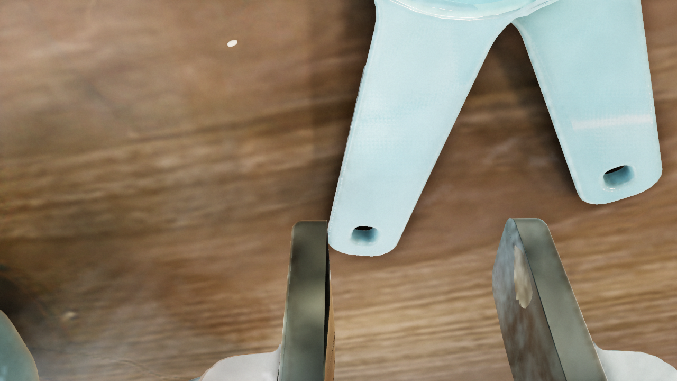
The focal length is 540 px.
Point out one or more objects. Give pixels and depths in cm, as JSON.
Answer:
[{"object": "blue measuring cup", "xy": [440, 56], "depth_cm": 10.7}]

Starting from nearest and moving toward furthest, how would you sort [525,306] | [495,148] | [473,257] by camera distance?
[525,306] → [495,148] → [473,257]

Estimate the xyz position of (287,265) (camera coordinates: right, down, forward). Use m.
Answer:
(-0.017, 0.024, 0.177)

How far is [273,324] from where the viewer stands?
7.55 inches

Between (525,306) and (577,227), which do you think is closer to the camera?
(525,306)

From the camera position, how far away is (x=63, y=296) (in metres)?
0.185

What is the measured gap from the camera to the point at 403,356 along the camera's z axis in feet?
0.658

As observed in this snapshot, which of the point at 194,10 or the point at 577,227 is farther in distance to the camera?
the point at 577,227

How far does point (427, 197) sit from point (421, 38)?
6.6 centimetres

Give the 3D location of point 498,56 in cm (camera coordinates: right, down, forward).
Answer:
(4.1, -3.4, 13.8)

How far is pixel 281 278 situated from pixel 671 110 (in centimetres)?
12.5

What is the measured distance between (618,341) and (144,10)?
0.189 m

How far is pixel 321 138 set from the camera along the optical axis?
0.151m

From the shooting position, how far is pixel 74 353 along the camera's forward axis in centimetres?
20.0

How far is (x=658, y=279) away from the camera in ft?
0.587

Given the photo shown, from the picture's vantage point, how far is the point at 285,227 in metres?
0.168

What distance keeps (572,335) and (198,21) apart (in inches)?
4.25

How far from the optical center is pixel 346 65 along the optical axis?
0.140 m
